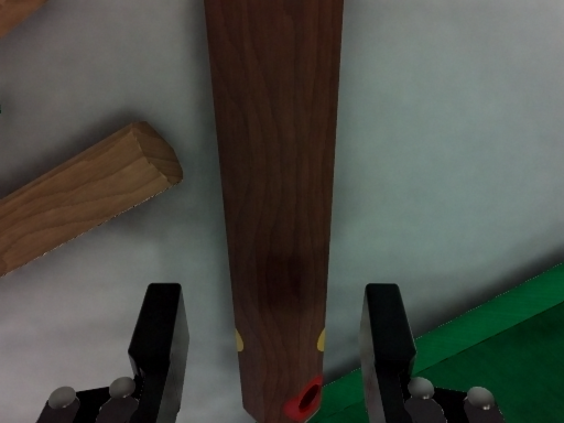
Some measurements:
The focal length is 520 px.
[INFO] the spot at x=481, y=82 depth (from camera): 11.6 cm.
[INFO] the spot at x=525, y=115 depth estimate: 12.1 cm.
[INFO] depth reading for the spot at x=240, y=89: 9.3 cm.
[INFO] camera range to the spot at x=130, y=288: 15.5 cm.
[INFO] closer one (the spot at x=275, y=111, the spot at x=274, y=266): The spot at x=275, y=111.
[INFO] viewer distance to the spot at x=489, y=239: 14.4 cm.
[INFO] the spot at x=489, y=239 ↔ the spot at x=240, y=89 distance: 8.7 cm.
